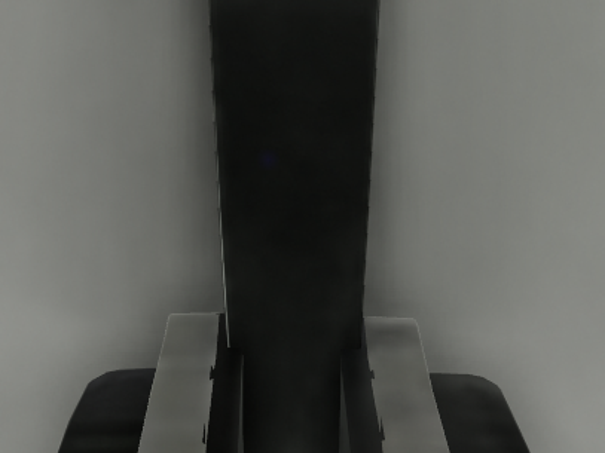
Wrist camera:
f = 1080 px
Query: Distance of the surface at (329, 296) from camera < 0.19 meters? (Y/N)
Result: Y.
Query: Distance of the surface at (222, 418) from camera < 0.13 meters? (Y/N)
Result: Y.
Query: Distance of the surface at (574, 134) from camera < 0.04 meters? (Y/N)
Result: N.
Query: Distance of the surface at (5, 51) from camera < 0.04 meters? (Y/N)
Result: N.
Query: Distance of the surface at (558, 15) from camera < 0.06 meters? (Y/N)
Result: N.
